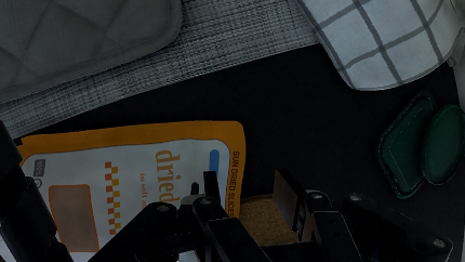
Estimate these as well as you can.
Q1. Is the gripper more to the left than the white checkered cloth at (358,11) is? Yes or no?
A1. Yes.

Q2. How far is the angular green container at (396,156) beyond where the jaws currently end, along the gripper axis?
A2. 53 millimetres.

Q3. How much should the hand move in the plane perpendicular to the gripper's axis to point right at the spot at (190,65)?
A3. 32 millimetres to the left and 70 millimetres up.

Q4. How much more must the gripper move forward for its fingers to be level with the oval green lid at (444,165)?
A4. 50 millimetres.

Q5. In a straight line, how far is the spot at (238,90) from the fingertips?
A5. 78 millimetres.

